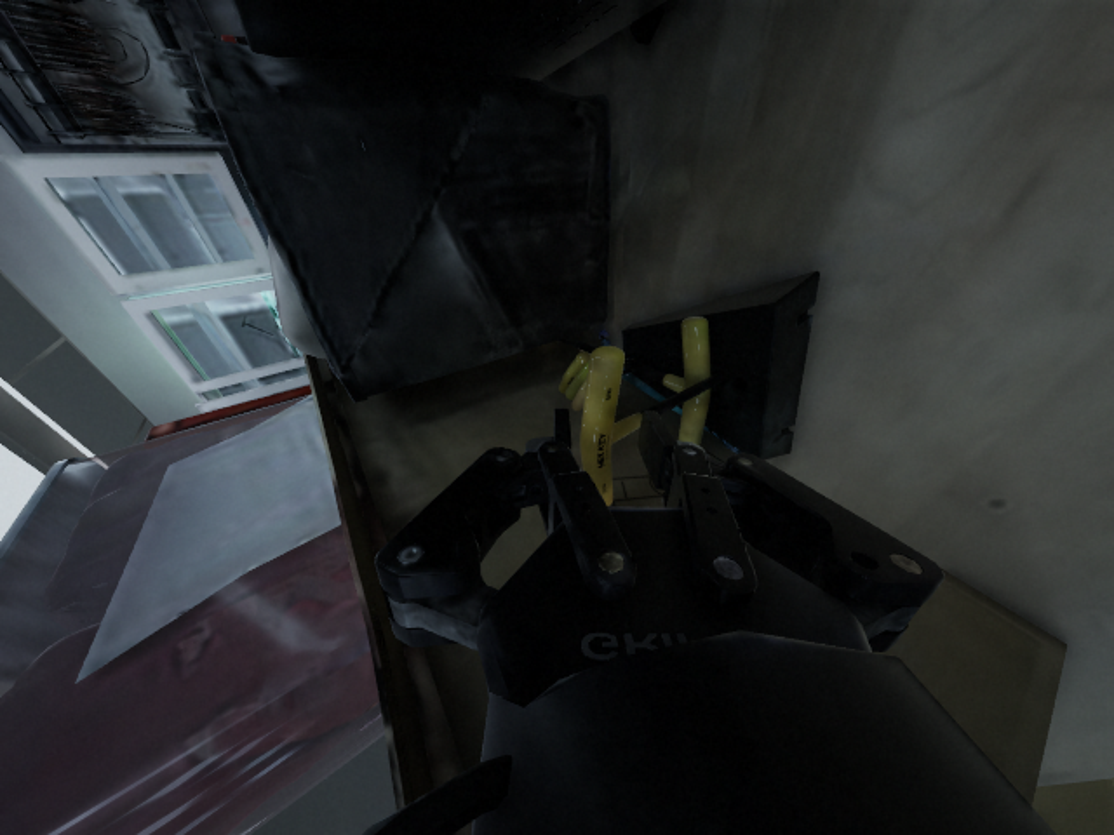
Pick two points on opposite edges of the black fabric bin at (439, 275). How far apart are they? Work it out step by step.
Actual span ≈ 32.5 cm
Edge pixels: (261, 221), (610, 114)
Span in the image = sqrt((610 - 261)^2 + (221 - 114)^2) = 365 px
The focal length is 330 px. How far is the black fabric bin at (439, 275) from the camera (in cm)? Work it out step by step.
Distance from the camera = focal length * actual span / span in the image = 330 * 32.5 / 365 = 29.4 cm
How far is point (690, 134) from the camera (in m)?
0.28
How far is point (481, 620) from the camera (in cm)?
7.2
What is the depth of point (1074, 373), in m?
0.17
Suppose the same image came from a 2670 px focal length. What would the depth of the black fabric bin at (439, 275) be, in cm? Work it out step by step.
Distance from the camera = focal length * actual span / span in the image = 2670 * 32.5 / 365 = 237.7 cm
